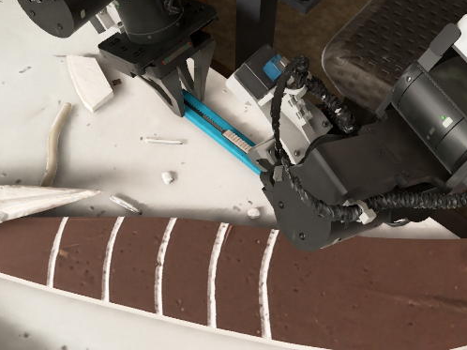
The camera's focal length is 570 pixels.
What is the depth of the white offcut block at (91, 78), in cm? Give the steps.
Actual span ≈ 3.2 cm
Edges: (76, 87), (103, 72)
Apparent span = √((103 - 76)² + (87 - 72)²) = 31 px
Depth = focal length · actual span / apparent span = 570 · 3.2 / 31 = 58.8 cm
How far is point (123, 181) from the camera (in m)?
0.55
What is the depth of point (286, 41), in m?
1.41
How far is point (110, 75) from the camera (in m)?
0.62
